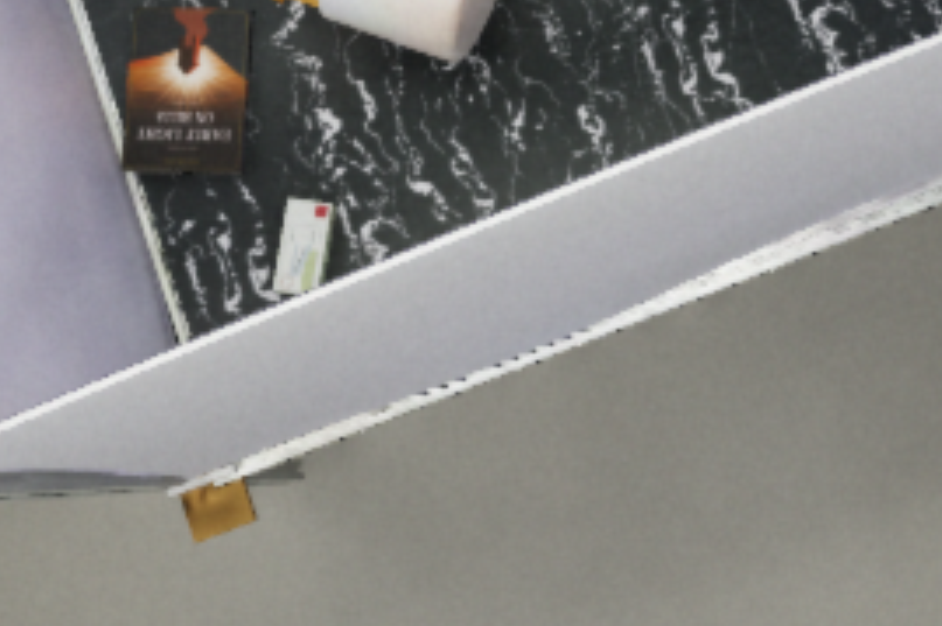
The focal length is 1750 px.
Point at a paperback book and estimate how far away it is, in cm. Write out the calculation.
Position in the image: (204, 54)
Edge pixels: (182, 170), (193, 7)
Size in pixels = sqrt((193 - 182)**2 + (170 - 7)**2) = 163 px
True size ~ 20.2 cm
Distance = focal length * true size / size in pixels = 1750 * 20.2 / 163 = 216.9 cm
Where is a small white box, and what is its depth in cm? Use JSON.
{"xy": [302, 215], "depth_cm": 206.7}
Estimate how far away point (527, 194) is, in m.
2.104
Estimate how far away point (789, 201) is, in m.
1.801
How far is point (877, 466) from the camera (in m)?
2.781
